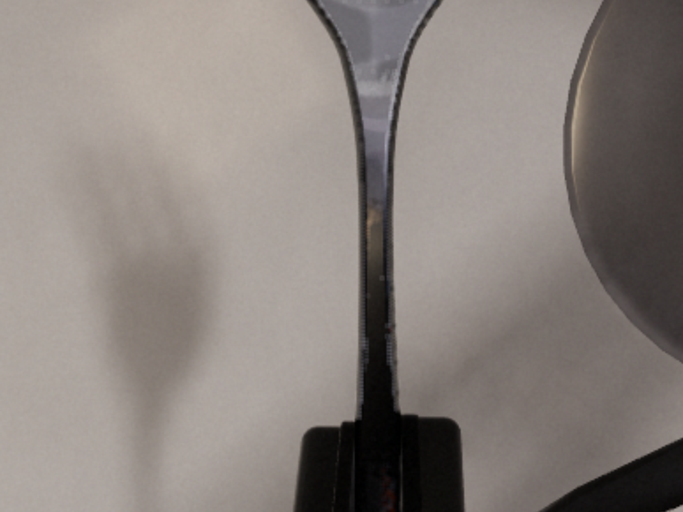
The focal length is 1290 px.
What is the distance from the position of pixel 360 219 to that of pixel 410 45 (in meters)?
0.020

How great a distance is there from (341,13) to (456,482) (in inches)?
2.08

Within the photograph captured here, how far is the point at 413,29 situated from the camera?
0.138 meters

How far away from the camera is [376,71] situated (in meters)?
0.137

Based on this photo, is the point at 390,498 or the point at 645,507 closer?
the point at 645,507

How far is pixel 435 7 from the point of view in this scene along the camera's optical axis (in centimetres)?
13.8

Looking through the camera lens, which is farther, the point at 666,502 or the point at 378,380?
the point at 378,380

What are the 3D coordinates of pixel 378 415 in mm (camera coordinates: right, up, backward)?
(4, -18, -148)

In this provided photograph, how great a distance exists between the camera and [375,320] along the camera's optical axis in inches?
5.59

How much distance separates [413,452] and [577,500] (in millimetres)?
57

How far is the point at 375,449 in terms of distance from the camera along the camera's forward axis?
0.150m

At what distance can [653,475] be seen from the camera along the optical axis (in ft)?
0.292

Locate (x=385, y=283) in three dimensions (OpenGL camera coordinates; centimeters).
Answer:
(0.5, -0.3, -14.0)

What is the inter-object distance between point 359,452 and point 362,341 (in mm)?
15

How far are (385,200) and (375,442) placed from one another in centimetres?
3.0

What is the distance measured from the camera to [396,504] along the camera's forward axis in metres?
0.153

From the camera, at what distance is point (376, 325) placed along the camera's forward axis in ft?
0.467

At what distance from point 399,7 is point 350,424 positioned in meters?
0.049

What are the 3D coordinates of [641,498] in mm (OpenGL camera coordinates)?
(21, -17, -89)

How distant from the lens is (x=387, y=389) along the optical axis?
146 millimetres
